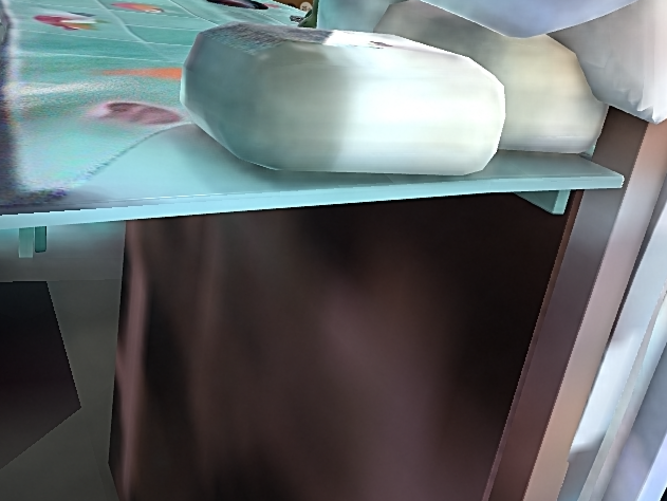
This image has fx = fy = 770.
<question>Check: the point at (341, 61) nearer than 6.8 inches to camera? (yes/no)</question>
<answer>no</answer>
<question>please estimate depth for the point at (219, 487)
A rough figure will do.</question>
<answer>41 inches</answer>
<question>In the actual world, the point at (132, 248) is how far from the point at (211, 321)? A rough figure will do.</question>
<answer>20 inches</answer>
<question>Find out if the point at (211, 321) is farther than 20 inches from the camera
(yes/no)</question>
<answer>yes</answer>
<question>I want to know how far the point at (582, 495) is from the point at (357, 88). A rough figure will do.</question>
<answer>15 inches</answer>
